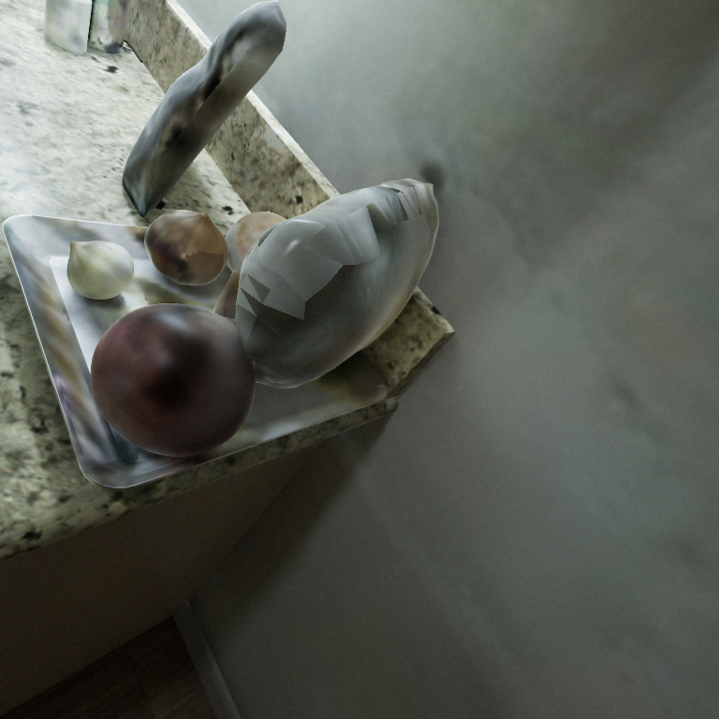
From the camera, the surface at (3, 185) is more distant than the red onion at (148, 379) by 0.156 meters.
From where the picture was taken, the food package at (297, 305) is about 0.248 meters away.
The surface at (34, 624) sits 0.505 meters from the camera.
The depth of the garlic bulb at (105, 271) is 0.341 meters.
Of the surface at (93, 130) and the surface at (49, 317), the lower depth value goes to the surface at (49, 317).
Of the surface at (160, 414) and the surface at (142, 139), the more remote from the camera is the surface at (142, 139).
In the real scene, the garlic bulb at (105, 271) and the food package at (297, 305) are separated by 0.186 meters, point to point.
